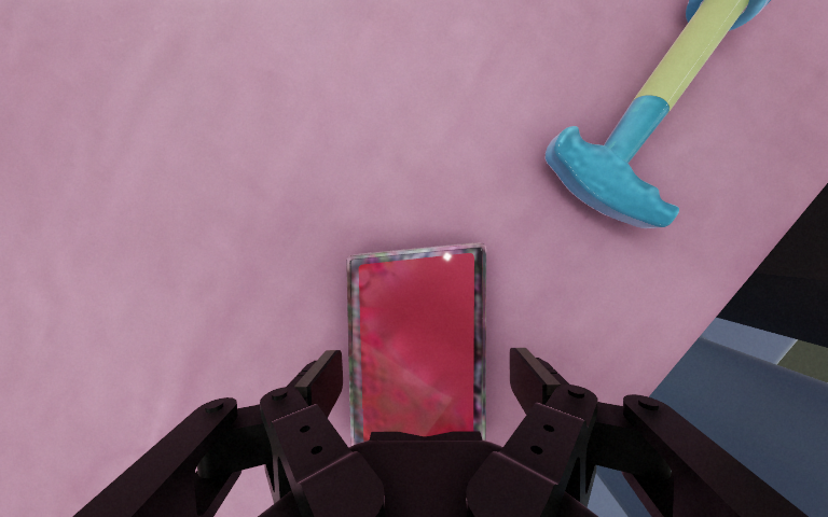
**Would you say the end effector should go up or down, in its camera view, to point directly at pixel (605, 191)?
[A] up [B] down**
A

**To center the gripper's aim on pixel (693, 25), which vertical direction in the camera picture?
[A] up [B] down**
A

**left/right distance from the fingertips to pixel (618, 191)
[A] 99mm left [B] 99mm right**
B

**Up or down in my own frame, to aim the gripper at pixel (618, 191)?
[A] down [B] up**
B

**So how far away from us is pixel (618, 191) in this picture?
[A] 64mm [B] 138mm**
B

